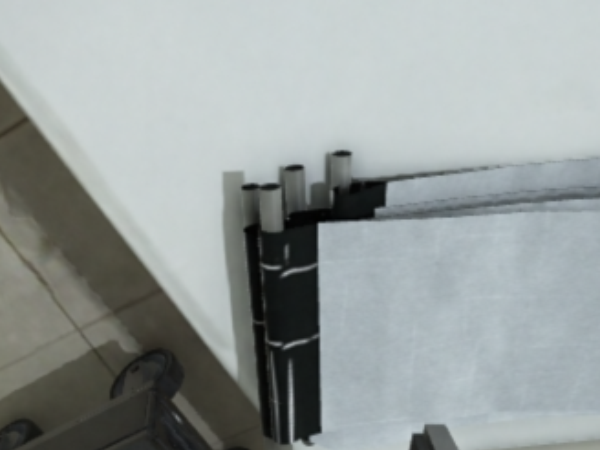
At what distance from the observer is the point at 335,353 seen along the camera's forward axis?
13.30 inches

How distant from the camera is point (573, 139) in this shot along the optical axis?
0.34 m

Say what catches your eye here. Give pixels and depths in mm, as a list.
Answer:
- grey fabric panel (416, 328): 339 mm

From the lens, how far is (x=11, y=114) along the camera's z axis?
104.5cm

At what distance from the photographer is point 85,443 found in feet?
3.13

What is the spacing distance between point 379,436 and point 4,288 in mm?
1012

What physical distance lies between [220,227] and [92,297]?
37.78 inches

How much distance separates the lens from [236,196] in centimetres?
32.5

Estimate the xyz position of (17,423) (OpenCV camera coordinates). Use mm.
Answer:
(-602, 422, 1279)

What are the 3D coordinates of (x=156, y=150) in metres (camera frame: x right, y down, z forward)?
(-0.070, -0.036, 0.310)

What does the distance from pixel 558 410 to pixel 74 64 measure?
32.0cm

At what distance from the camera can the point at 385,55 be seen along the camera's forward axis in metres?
0.31

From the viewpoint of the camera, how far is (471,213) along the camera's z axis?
0.33 meters

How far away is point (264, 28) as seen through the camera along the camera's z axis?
0.963 ft

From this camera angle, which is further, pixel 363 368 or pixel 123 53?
pixel 363 368

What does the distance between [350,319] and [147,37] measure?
0.546 feet

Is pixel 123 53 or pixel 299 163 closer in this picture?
pixel 123 53

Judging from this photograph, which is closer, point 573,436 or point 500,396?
point 500,396
